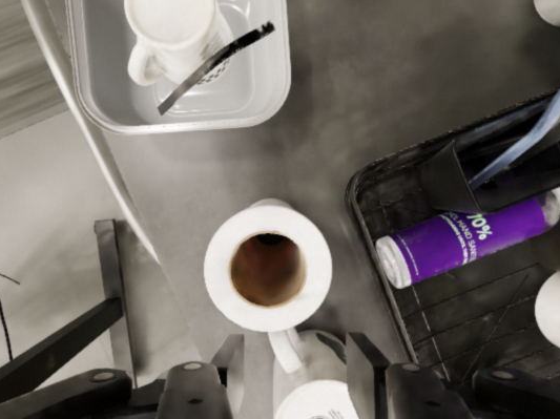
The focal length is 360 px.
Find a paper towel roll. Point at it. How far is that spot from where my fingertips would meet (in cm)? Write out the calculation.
Where the fingertips would meet: pixel (295, 363), depth ≈ 13.0 cm
Paper towel roll: pixel (283, 274), depth ≈ 24.0 cm
Forward = object depth - fingertip depth = 24.0 - 13.0 = 11.0 cm
Right of the fingertips ≈ -0.4 cm
Down from the fingertips ≈ -1.2 cm
Straight-line distance = sqrt(forward^2 + right^2 + down^2) = sqrt(11.0^2 + (-0.4)^2 + (-1.2)^2) = 11.1 cm
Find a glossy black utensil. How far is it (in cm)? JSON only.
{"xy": [223, 51], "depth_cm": 31.6}
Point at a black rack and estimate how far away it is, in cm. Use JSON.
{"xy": [384, 167], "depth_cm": 29.1}
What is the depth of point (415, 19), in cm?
37.8
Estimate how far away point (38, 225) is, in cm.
124.2
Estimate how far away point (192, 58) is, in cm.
31.3
